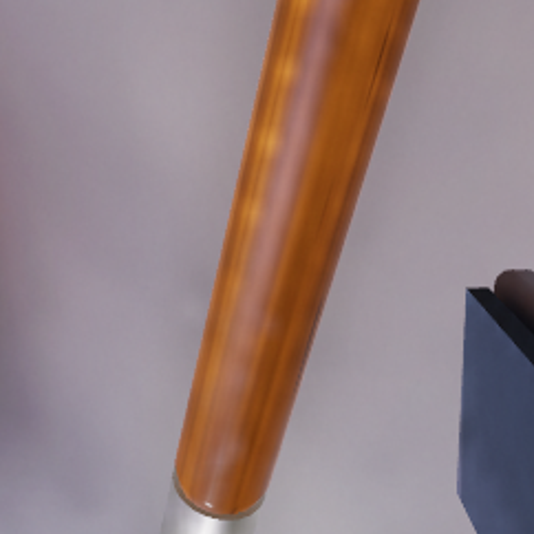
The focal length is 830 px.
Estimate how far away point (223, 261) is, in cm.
14.3
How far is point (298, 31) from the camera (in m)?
0.121
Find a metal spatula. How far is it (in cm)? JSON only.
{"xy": [336, 100], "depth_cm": 12.2}
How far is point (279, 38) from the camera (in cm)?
12.4
